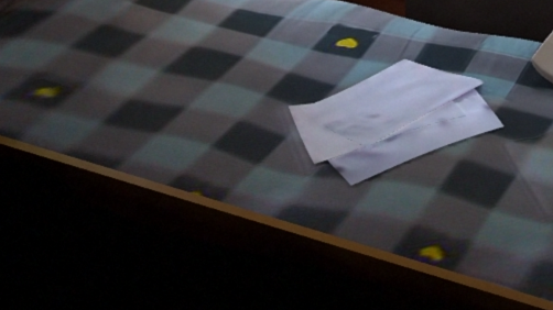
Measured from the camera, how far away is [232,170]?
216.3cm

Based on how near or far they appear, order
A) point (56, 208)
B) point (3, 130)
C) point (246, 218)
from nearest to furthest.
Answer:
1. point (246, 218)
2. point (56, 208)
3. point (3, 130)

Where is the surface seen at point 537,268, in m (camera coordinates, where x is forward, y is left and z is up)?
(1.859, -0.407, -0.178)

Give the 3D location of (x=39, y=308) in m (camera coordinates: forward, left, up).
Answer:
(2.152, 0.418, -0.272)

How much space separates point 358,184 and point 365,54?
0.477 meters

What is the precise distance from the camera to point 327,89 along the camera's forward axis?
2.390 meters

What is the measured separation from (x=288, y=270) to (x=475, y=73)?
78.5 cm

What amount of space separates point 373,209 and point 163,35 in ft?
2.513

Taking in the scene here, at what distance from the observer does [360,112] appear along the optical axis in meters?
2.299

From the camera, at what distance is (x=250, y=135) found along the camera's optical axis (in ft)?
7.401

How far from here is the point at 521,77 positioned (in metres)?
2.338

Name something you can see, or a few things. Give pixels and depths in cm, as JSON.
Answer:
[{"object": "paper sheet", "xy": [381, 103], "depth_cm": 231.2}, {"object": "white paper", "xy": [419, 140], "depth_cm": 216.2}]

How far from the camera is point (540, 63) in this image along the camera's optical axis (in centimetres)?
227.5

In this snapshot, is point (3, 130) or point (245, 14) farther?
point (245, 14)

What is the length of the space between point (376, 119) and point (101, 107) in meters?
0.531

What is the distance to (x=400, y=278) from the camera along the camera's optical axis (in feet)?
5.400

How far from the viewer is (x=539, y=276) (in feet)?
6.049

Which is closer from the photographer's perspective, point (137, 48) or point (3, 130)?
point (3, 130)
